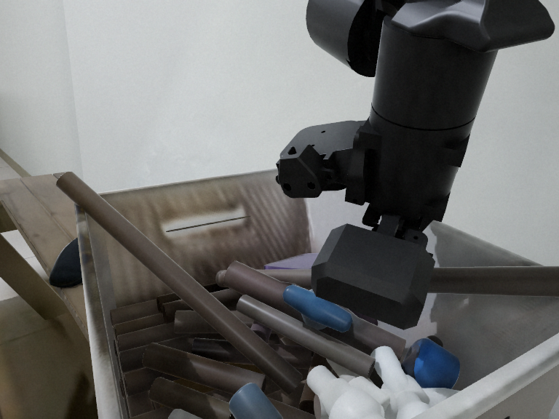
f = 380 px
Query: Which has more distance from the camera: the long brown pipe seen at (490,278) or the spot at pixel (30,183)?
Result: The spot at pixel (30,183)
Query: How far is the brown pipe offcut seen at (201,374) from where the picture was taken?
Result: 12.9 in
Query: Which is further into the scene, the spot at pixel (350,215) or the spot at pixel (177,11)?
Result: The spot at pixel (177,11)
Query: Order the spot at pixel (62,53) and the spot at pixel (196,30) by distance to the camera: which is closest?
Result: The spot at pixel (196,30)
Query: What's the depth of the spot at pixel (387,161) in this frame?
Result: 8.9 in
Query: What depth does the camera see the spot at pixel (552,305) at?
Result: 10.8 in
